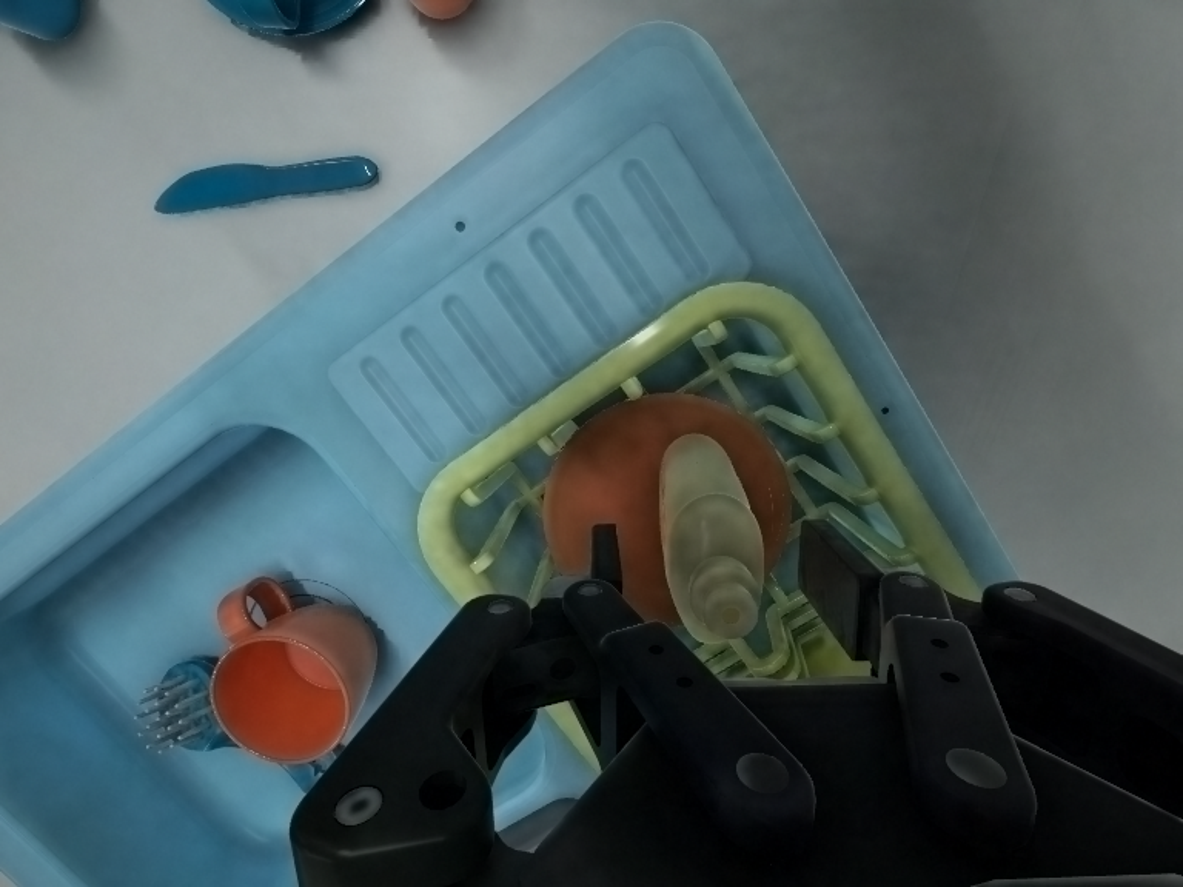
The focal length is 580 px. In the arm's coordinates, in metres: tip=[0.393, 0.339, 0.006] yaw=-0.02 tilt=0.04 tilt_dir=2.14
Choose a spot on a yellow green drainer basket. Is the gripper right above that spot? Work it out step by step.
Yellow green drainer basket: pixel (727, 297)
Spot straight below the gripper: (679, 482)
Error right in the picture ≈ 0.007 m
Error up in the picture ≈ 0.071 m
Picture right, in the arm's axes = (cos(yaw), sin(yaw)) = (cos(-0.02), sin(-0.02)) = (1.000, -0.020)
Picture up, in the arm's axes = (-sin(yaw), cos(yaw)) = (0.020, 1.000)
Move = error right * picture right + error up * picture up = 0.007 * (1.000, -0.020) + 0.071 * (0.020, 1.000) = (0.008, 0.071) m
Goal = tip + move = (0.393, 0.339) + (0.008, 0.071) = (0.401, 0.410) m
Length of the move = sqrt(0.008^2 + 0.071^2) = 0.071 m
Lined up (within 0.02 m)? 0.071 >= 0.02, so no
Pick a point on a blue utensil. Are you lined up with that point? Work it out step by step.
Blue utensil: pixel (184, 721)
Spot straight below the gripper: (679, 482)
Error right in the picture ≈ -0.212 m
Error up in the picture ≈ -0.096 m
Picture right, in the arm's axes = (cos(yaw), sin(yaw)) = (cos(-0.02), sin(-0.02)) = (1.000, -0.020)
Picture up, in the arm's axes = (-sin(yaw), cos(yaw)) = (0.020, 1.000)
Move = error right * picture right + error up * picture up = -0.212 * (1.000, -0.020) + (-0.096) * (0.020, 1.000) = (-0.214, -0.092) m
Goal = tip + move = (0.393, 0.339) + (-0.214, -0.092) = (0.179, 0.247) m
Length of the move = sqrt((-0.214)^2 + (-0.092)^2) = 0.233 m
Lined up (within 0.02 m)? 0.233 >= 0.02, so no
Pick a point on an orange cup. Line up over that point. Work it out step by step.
Orange cup: pixel (262, 699)
Spot straight below the gripper: (679, 482)
Error right in the picture ≈ -0.183 m
Error up in the picture ≈ -0.093 m
Picture right, in the arm's axes = (cos(yaw), sin(yaw)) = (cos(-0.02), sin(-0.02)) = (1.000, -0.020)
Picture up, in the arm's axes = (-sin(yaw), cos(yaw)) = (0.020, 1.000)
Move = error right * picture right + error up * picture up = -0.183 * (1.000, -0.020) + (-0.093) * (0.020, 1.000) = (-0.185, -0.089) m
Goal = tip + move = (0.393, 0.339) + (-0.185, -0.089) = (0.208, 0.250) m
Length of the move = sqrt((-0.185)^2 + (-0.089)^2) = 0.205 m
Lined up to begin with (within 0.02 m)? 0.205 >= 0.02, so no
